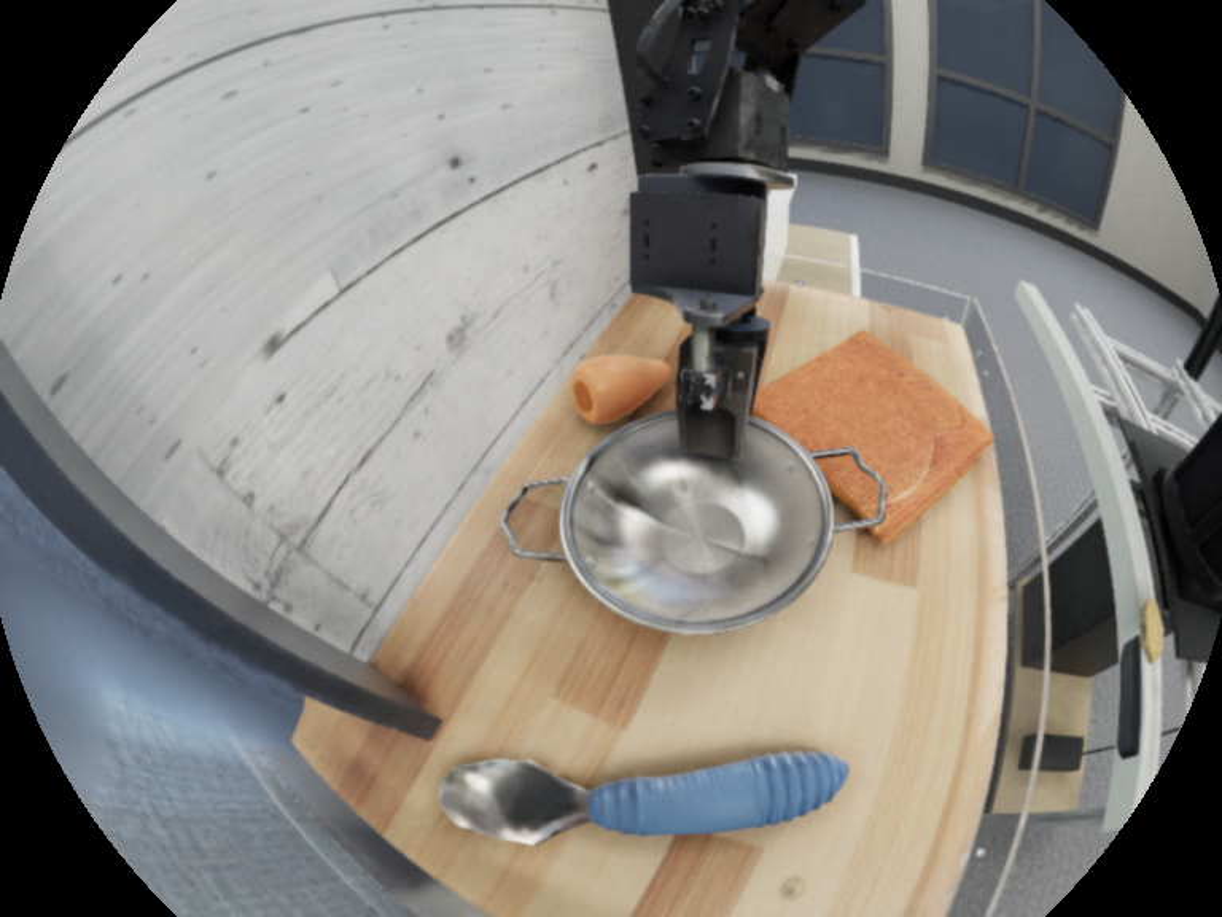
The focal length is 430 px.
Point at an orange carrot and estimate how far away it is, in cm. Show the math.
Location: (622, 389)
Opposite edges: (571, 389), (658, 389)
Size in pixels = 658 − 571 = 87 px
True size ≈ 4.4 cm
Depth = focal length × true size ÷ size in pixels = 430 × 4.4 ÷ 87 = 21.7 cm
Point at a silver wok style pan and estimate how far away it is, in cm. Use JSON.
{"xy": [704, 565], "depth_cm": 16.2}
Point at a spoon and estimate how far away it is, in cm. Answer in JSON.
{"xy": [543, 811], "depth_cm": 11.0}
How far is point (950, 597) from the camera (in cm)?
13.2
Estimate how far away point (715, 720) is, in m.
0.13
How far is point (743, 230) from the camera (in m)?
0.12
